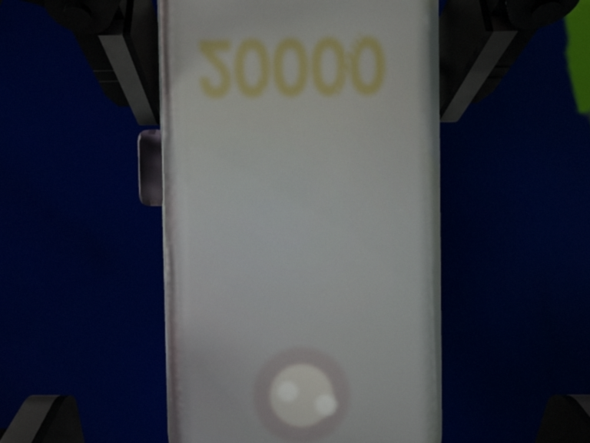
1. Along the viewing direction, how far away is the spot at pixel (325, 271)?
12.2 cm
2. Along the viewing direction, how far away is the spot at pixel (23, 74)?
26.4 cm
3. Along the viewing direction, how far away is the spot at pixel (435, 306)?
12.5 cm
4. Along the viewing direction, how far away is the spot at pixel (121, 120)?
26.7 cm
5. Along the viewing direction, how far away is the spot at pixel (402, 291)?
12.3 cm
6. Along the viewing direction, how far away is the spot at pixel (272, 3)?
11.9 cm
